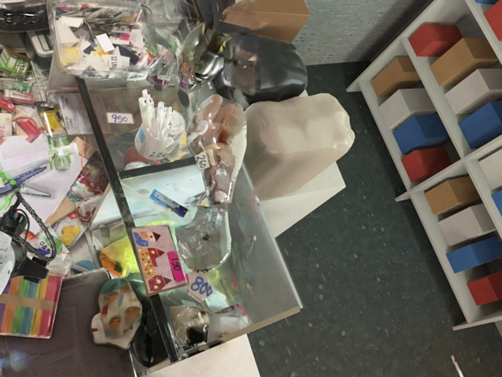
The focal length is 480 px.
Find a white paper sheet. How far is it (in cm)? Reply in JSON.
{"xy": [14, 153], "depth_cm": 112.3}
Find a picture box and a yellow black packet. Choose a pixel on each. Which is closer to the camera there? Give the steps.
Picture box: pixel (161, 269), depth ≈ 85.9 cm
Yellow black packet: pixel (53, 125), depth ≈ 118.3 cm
Depths: 85.9 < 118.3
Closer: picture box
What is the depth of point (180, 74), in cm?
106.4
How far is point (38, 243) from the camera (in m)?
1.059
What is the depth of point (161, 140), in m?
0.886
